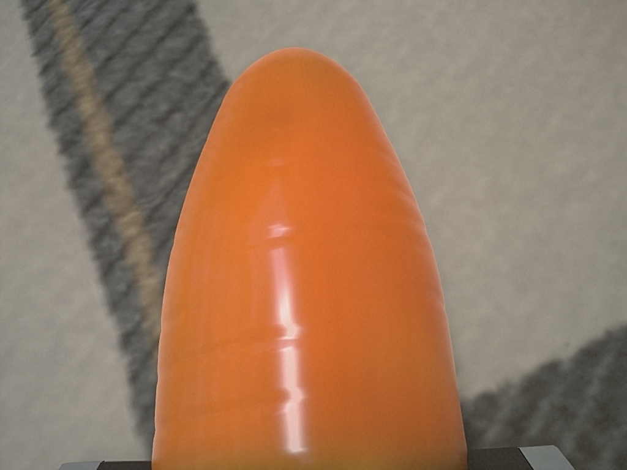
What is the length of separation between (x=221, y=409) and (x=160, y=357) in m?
0.016

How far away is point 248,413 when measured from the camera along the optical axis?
6.7 centimetres

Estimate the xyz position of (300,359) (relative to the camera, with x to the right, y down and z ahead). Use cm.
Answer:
(-0.1, 1.3, 6.8)

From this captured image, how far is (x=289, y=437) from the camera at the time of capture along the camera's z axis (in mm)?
65

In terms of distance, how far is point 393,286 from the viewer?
0.075 meters

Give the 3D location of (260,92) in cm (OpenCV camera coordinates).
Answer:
(-0.7, -1.9, 9.0)

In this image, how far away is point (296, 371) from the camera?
6.8 cm

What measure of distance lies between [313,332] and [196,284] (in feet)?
0.053

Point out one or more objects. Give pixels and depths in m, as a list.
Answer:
- orange toy carrot (293, 350): 0.069 m

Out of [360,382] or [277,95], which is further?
[277,95]

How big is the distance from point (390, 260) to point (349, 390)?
1.6cm

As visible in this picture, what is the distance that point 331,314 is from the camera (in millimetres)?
71

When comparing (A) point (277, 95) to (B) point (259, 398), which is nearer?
(B) point (259, 398)

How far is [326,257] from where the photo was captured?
73 mm

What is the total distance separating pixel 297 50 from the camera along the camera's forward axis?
0.098 metres

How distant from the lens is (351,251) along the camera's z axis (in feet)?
0.244

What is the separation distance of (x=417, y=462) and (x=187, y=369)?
27mm
